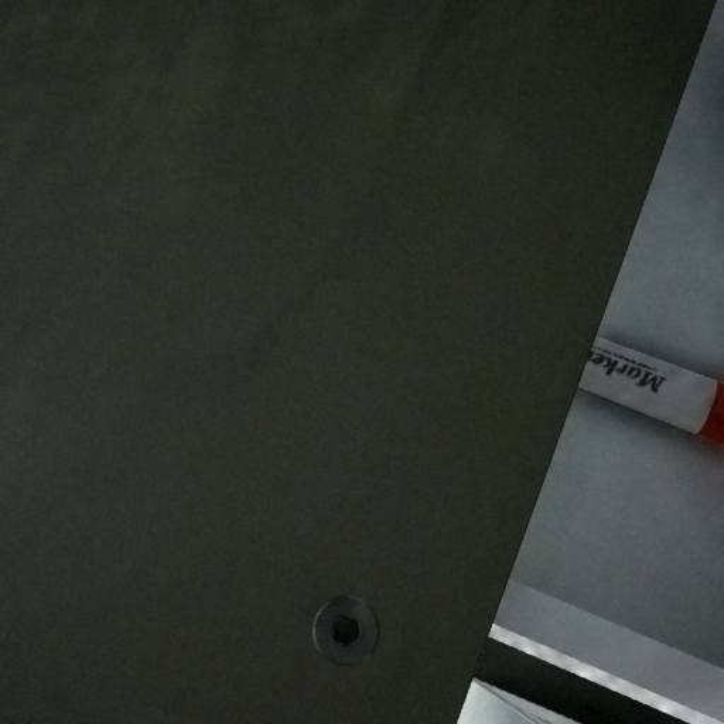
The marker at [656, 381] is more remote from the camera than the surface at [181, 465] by 17.6cm.
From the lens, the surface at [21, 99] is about 13.9cm away.
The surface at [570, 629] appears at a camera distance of 17.9cm.
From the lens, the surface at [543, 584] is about 29.5cm away.
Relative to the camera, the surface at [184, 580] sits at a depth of 11.7cm.
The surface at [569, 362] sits 12.5cm from the camera.
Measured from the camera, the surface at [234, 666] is 11.4cm away.
